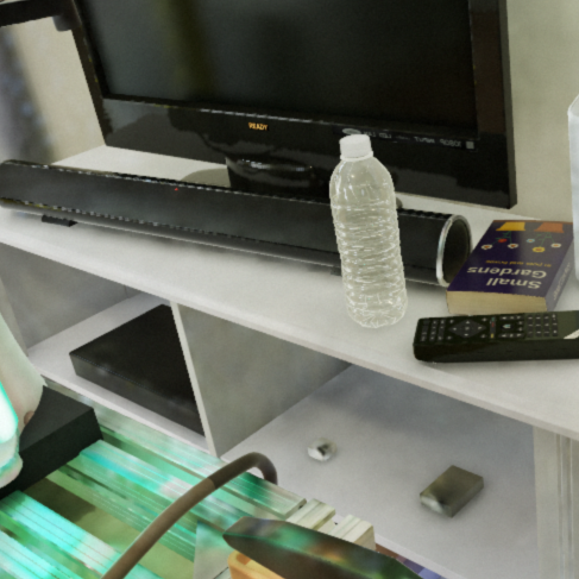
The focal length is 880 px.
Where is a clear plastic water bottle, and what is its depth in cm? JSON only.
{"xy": [367, 232], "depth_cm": 84.9}
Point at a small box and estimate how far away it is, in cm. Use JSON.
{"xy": [447, 501], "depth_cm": 108.3}
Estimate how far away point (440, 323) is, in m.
0.853
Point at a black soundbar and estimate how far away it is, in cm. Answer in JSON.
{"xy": [118, 194], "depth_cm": 119.9}
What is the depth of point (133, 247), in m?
1.192
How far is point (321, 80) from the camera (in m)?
1.141
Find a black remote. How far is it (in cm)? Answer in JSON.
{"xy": [561, 341], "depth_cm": 80.0}
